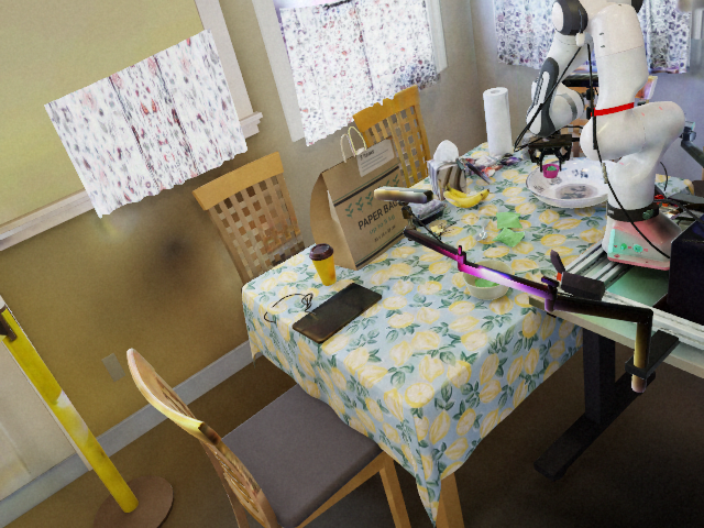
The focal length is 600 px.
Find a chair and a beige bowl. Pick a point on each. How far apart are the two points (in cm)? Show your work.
Chair: at (294, 465), depth ≈ 174.2 cm
Beige bowl: at (494, 295), depth ≈ 173.4 cm
Offset in the image plane ≈ 76.3 cm
Depth offset = 174.2 - 173.4 = 0.8 cm
Distance = √(offset in the image plane² + depth offset²) = √(76.3² + 0.8²) = 76.3 cm
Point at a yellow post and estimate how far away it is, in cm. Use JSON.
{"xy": [136, 499], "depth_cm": 234.2}
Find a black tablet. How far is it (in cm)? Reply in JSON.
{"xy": [351, 294], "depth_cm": 193.0}
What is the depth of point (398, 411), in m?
1.519
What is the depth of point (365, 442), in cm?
175.7
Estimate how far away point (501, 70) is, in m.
3.293
